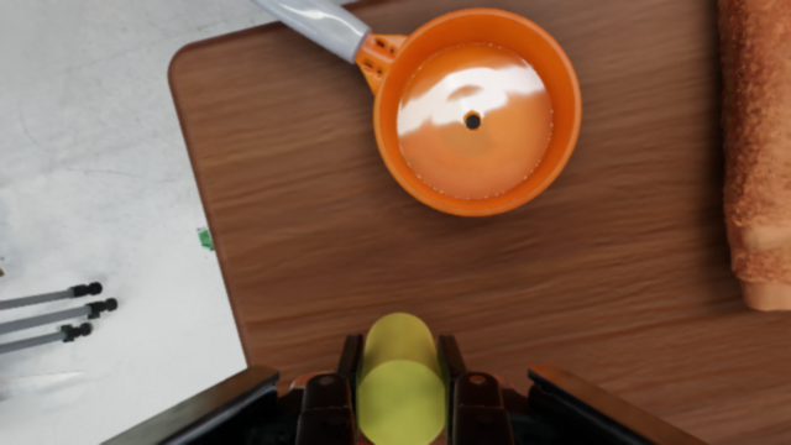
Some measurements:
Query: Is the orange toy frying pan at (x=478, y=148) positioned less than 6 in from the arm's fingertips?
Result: yes
